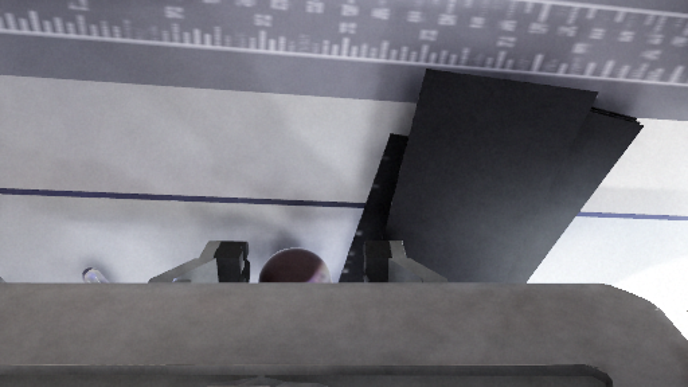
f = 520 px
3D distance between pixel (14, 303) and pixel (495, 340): 0.125 m
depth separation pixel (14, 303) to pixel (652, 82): 0.042 m
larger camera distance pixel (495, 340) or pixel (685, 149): pixel (685, 149)
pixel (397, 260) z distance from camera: 0.181 m
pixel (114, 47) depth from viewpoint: 0.156 m
